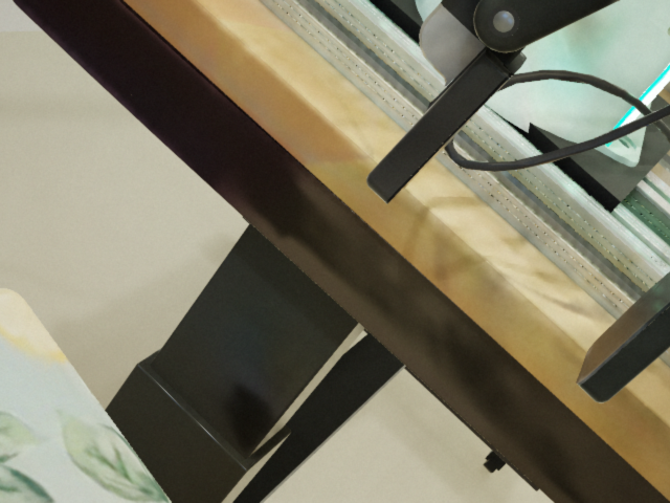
So is the point at column 131, row 43 further from the camera than 0.4 metres, would you say? Answer yes or no.

yes

Tell me the distance from the viewpoint to the point at column 451, row 331.

0.66 metres

Estimate, in the real 3D scene, the distance from the point at column 304, row 5 to the point at column 68, row 115.

1.39 metres

